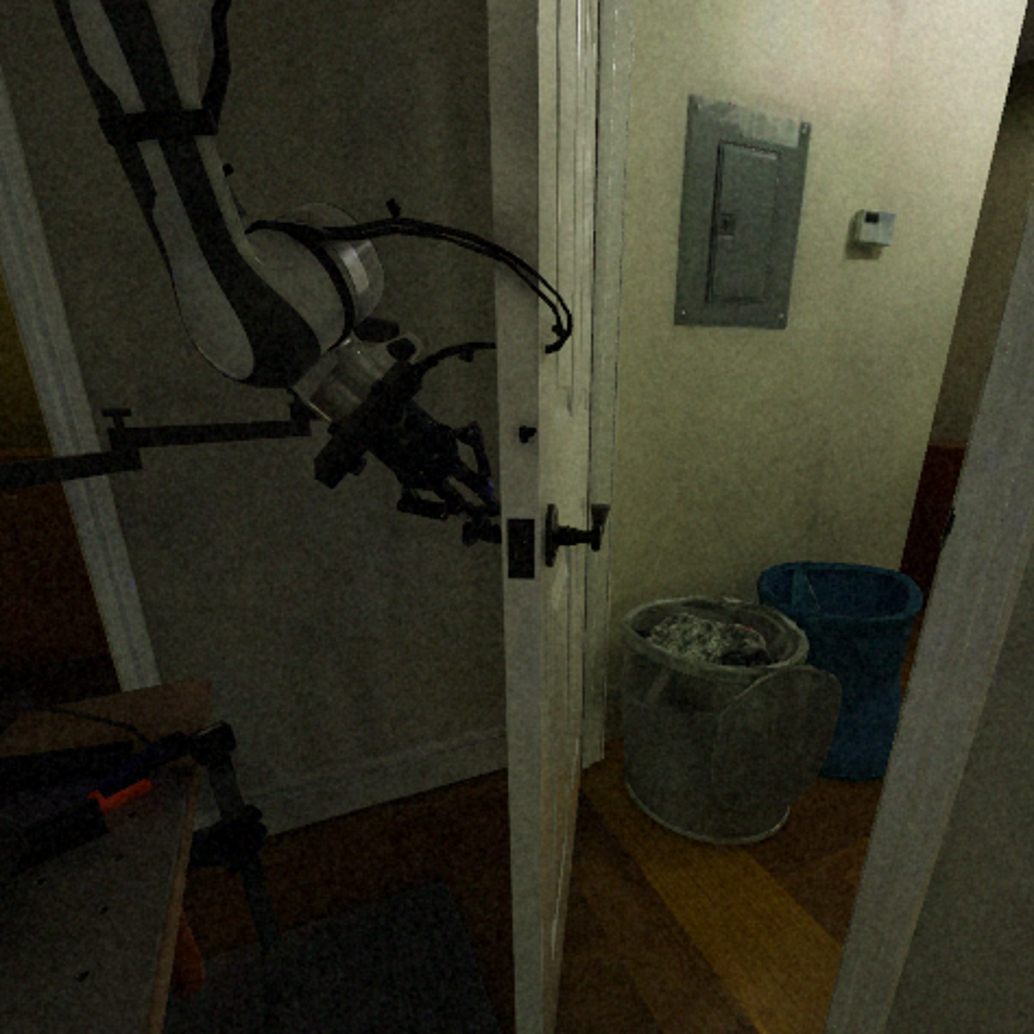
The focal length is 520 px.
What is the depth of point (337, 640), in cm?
123.1
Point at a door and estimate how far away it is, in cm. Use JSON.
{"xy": [546, 526], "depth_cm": 50.0}
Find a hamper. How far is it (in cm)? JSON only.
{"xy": [707, 760], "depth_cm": 123.5}
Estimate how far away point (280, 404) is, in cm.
104.8
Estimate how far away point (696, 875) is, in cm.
118.5
